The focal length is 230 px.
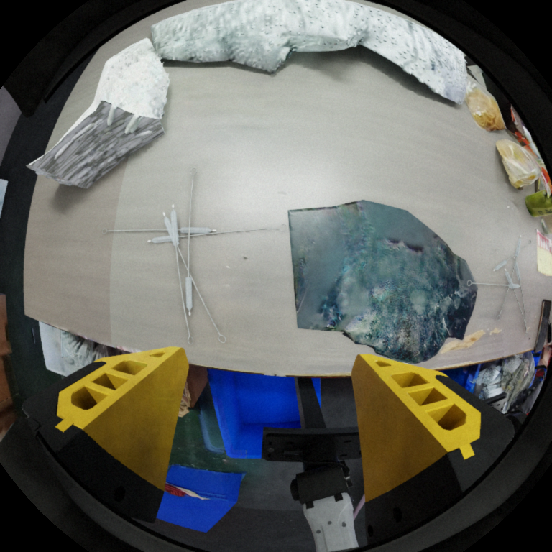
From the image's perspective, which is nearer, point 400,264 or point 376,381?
point 376,381

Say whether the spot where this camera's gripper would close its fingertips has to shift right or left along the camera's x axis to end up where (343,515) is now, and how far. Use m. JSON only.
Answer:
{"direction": "right", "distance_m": 0.085}

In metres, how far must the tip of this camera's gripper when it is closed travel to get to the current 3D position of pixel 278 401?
1.113

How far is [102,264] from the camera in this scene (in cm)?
36.1

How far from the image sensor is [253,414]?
103.8 cm

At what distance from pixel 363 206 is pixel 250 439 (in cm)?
110.3

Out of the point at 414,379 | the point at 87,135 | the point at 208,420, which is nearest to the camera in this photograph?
the point at 414,379

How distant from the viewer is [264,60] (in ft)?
1.072

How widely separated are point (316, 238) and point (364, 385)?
0.962 ft

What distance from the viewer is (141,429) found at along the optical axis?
5.3cm

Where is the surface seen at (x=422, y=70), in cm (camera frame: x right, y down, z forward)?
(31.9, -44.6, 27.9)

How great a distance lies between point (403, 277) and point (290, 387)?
2.895 ft

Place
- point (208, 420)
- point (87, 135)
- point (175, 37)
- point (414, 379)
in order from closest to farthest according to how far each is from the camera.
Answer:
point (414, 379) < point (87, 135) < point (175, 37) < point (208, 420)

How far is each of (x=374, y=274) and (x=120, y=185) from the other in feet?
1.647

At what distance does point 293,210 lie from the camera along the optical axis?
0.353m

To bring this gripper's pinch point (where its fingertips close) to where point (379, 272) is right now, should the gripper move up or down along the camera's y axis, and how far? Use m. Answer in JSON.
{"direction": "up", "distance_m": 0.043}

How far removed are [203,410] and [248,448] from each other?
339mm

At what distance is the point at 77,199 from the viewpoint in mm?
359

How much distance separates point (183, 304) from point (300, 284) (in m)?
0.190

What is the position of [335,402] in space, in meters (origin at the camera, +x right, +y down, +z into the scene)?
(0.308, 0.658, 1.040)

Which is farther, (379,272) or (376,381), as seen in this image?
(379,272)

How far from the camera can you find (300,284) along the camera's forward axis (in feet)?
1.162

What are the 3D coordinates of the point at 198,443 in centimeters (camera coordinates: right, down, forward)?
(-46.4, 99.8, 105.6)

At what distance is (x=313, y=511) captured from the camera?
0.178 meters

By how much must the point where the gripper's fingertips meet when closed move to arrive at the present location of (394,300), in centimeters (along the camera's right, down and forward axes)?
(20.5, 0.5, 26.0)

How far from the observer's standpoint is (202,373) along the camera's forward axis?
2.438 ft
